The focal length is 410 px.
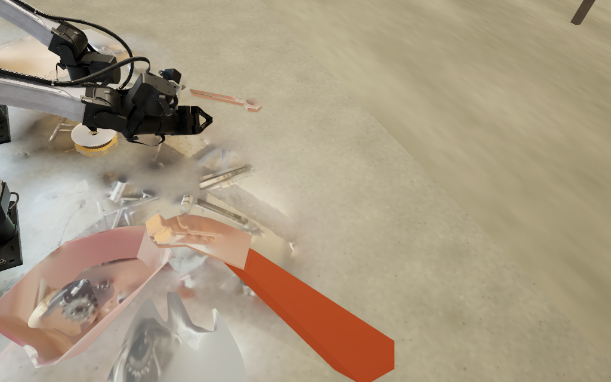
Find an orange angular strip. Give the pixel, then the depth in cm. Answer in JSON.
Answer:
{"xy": [358, 362], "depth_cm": 86.2}

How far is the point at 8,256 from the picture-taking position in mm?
924

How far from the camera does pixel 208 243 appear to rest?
0.92 m

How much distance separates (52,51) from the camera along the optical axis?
40.09 inches

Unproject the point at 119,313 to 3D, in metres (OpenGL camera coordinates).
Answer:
(-0.406, -0.267, -0.887)

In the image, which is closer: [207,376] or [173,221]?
[207,376]

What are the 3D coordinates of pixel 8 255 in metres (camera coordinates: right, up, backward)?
(-0.677, -0.146, -0.927)

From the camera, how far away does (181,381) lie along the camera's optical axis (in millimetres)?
759

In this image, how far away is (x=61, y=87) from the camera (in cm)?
74.5

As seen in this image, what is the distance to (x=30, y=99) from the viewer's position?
72.3 centimetres

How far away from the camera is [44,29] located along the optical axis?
38.59 inches

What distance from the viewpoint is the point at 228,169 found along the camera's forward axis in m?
1.21

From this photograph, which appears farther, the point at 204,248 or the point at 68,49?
the point at 68,49

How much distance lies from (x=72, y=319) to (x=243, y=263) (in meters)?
0.37

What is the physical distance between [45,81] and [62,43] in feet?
1.15

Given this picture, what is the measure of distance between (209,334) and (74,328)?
277mm

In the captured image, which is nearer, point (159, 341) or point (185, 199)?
point (159, 341)

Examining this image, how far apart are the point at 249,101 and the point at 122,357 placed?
3.092 ft
